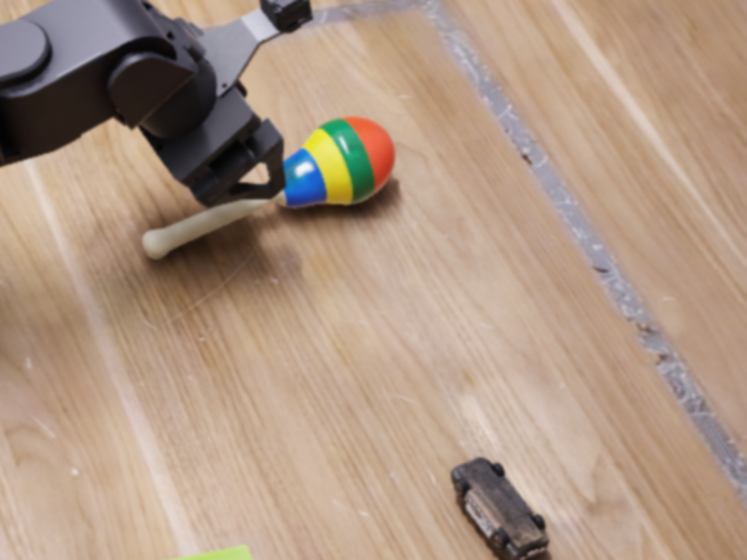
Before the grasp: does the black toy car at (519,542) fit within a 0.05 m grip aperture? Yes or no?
yes
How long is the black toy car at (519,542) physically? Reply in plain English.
It measures roughly 0.07 m.
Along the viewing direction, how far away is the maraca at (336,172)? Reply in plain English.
The depth is 1.43 m.
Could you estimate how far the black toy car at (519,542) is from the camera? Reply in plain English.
Roughly 1.25 m from the viewpoint.
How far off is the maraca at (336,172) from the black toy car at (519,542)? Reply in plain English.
That's roughly 0.30 m.
